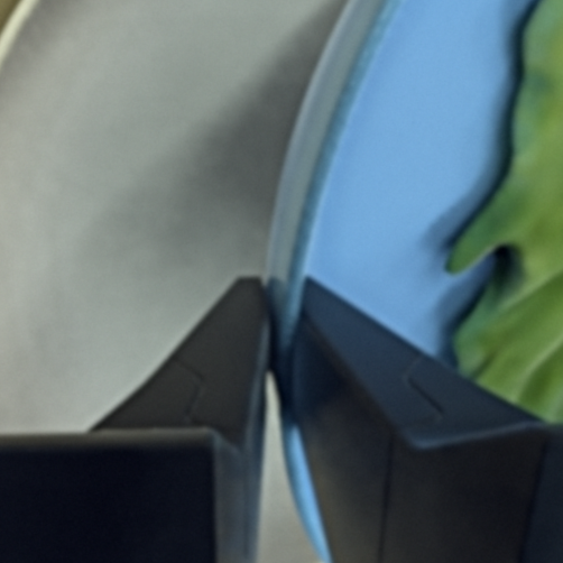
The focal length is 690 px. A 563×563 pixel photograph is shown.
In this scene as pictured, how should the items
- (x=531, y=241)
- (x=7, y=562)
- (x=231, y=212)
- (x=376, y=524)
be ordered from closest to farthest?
(x=7, y=562)
(x=376, y=524)
(x=531, y=241)
(x=231, y=212)

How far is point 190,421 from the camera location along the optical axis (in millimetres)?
65

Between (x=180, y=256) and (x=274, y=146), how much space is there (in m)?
0.04

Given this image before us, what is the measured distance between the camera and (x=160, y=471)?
0.04 m

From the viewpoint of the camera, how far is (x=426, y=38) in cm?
12.5

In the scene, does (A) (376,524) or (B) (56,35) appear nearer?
(A) (376,524)

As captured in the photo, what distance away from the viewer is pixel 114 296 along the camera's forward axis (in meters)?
0.17

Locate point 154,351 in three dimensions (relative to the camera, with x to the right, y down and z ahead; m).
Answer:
(-0.035, 0.019, 0.188)

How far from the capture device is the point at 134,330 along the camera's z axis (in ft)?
0.60

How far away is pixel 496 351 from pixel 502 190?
0.04 meters

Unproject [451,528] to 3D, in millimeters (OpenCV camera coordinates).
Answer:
(12, 18, 54)

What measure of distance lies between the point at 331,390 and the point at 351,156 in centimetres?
5.8

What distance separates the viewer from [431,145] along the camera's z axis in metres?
0.14

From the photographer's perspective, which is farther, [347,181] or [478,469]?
[347,181]

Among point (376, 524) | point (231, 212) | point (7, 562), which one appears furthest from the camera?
point (231, 212)

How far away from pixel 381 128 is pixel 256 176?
0.192 ft

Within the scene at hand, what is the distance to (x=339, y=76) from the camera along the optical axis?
0.282 feet

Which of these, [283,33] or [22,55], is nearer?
[22,55]

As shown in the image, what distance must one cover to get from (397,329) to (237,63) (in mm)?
74

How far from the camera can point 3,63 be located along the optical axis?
118mm

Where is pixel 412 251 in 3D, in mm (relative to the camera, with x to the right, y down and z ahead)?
(27, -6, 146)

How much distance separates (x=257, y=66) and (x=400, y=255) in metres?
0.06

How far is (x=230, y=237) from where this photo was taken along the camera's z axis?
18.5 cm
